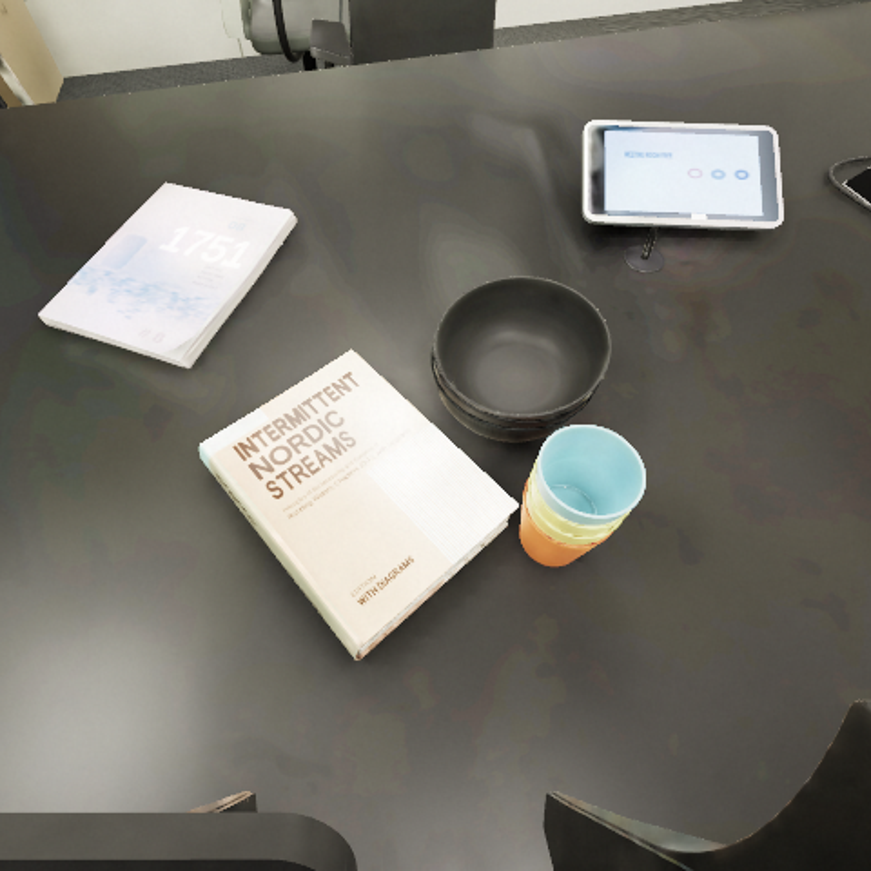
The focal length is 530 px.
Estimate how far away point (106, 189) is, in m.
0.798
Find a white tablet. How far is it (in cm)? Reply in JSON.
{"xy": [632, 166], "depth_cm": 72.5}
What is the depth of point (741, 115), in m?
0.909
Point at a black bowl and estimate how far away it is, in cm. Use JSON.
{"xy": [516, 349], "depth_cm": 58.6}
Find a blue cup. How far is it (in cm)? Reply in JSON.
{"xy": [579, 461], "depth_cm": 43.9}
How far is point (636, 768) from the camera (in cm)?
40.8
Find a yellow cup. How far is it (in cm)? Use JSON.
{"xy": [538, 516], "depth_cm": 40.9}
